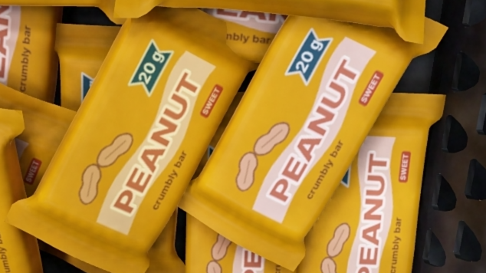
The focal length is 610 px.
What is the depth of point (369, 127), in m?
0.155
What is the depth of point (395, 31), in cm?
15.0
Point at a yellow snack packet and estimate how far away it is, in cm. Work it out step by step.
Pixel: (266, 213)
Endpoints: (251, 79), (360, 147)
Size in pixels = √((360 - 251)² + (147 - 79)²) = 128 px
True size ≈ 3.3 cm
Depth = focal length · true size / size in pixels = 610 · 3.3 / 128 = 15.7 cm
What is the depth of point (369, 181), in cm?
17.0
